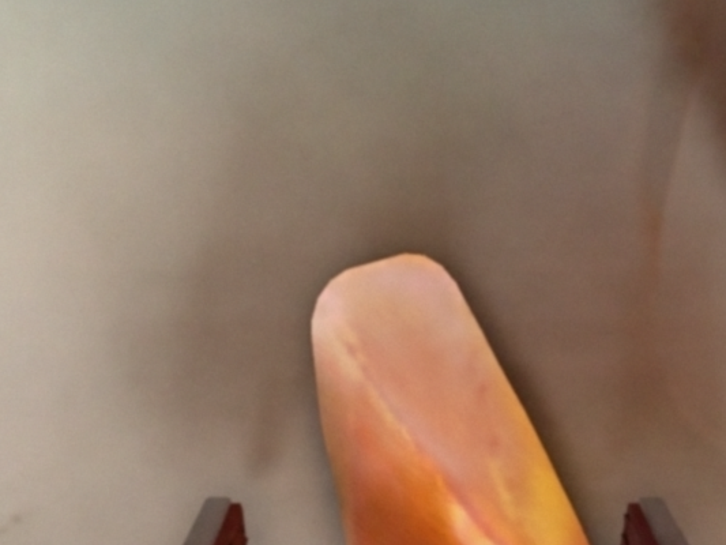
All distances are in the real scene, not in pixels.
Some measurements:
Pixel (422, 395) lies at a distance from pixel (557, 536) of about 0.044m.
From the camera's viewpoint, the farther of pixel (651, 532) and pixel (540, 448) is pixel (540, 448).
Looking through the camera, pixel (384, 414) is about 0.144m away.
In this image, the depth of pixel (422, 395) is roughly 0.144m.
